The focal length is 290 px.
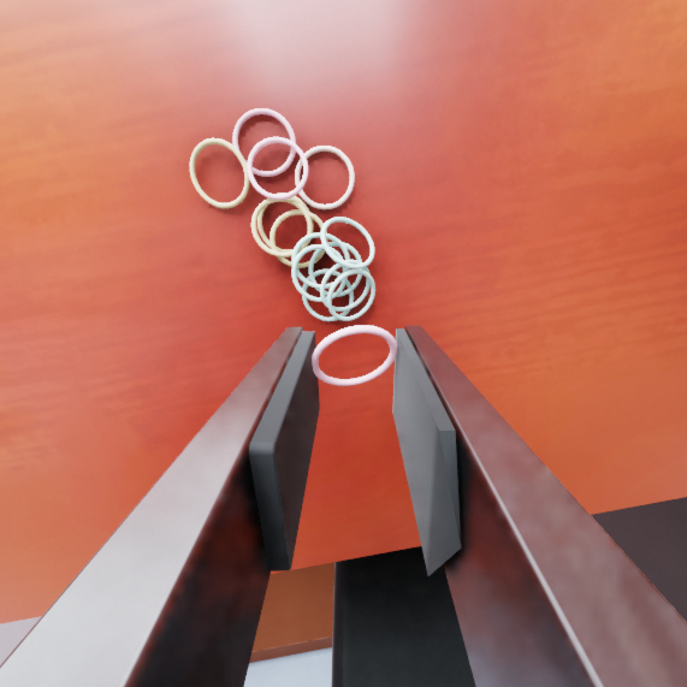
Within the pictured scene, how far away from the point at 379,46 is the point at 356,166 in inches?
1.37

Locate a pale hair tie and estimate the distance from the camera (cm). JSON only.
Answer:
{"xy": [330, 206], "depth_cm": 10.3}

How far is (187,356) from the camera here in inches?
4.94

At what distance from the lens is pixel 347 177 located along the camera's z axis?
10.2 centimetres

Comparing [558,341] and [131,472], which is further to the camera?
[131,472]

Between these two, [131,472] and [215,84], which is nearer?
[215,84]

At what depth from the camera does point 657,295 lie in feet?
0.38

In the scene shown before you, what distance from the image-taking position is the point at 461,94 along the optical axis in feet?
0.30

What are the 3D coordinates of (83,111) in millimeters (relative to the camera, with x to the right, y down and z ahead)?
(-83, -75, 97)

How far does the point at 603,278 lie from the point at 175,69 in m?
0.17

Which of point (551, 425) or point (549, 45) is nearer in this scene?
point (549, 45)

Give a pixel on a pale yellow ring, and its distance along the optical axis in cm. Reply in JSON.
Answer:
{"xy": [244, 165], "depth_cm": 9.8}

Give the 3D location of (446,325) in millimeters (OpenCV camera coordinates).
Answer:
(44, -8, 120)

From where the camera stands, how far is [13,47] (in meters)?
0.09

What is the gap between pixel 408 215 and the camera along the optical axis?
0.347 ft

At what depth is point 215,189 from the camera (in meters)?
0.10

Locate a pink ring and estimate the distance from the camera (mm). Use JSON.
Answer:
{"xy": [315, 357], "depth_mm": 65}

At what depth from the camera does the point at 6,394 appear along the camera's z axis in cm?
13.2

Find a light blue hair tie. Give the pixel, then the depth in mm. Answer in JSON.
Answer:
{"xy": [371, 244], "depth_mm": 105}

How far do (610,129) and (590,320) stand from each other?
0.232 ft
